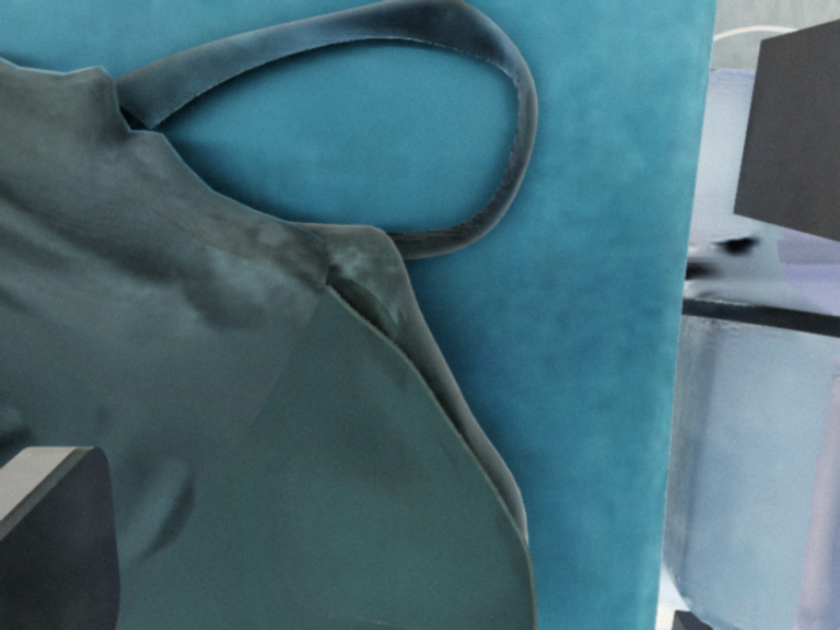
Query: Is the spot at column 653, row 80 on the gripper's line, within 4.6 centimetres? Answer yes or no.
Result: no
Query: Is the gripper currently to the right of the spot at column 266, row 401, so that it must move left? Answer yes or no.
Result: yes
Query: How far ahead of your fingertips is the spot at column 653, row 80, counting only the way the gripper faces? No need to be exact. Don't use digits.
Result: thirty centimetres
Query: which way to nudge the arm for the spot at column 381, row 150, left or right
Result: left
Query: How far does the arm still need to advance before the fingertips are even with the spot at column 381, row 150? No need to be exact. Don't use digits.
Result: thirty centimetres
